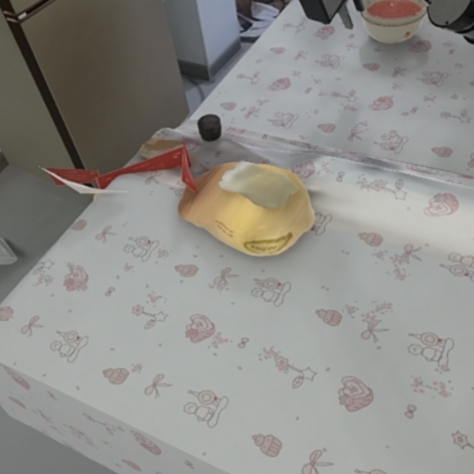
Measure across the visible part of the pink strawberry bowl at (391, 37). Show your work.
Actual span ≈ 10.1 cm
Edges: (365, 28), (420, 26)
Span in the image = √((420 − 365)² + (28 − 26)²) = 55 px
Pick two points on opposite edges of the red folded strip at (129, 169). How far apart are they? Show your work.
Actual span ≈ 21.7 cm
Edges: (49, 175), (193, 165)
Span in the image = √((193 − 49)² + (175 − 165)²) = 144 px
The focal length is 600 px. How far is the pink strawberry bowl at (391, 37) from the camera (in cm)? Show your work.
Distance from the camera = focal length × actual span ÷ span in the image = 600 × 10.1 ÷ 55 = 110.2 cm
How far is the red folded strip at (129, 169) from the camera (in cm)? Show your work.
Distance from the camera = focal length × actual span ÷ span in the image = 600 × 21.7 ÷ 144 = 90.4 cm
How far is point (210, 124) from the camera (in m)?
0.934
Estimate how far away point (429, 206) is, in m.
0.780
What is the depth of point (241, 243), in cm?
76.8
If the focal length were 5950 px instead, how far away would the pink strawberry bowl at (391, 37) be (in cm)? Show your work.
Distance from the camera = focal length × actual span ÷ span in the image = 5950 × 10.1 ÷ 55 = 1092.6 cm
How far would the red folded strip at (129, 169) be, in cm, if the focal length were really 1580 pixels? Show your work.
Distance from the camera = focal length × actual span ÷ span in the image = 1580 × 21.7 ÷ 144 = 238.1 cm
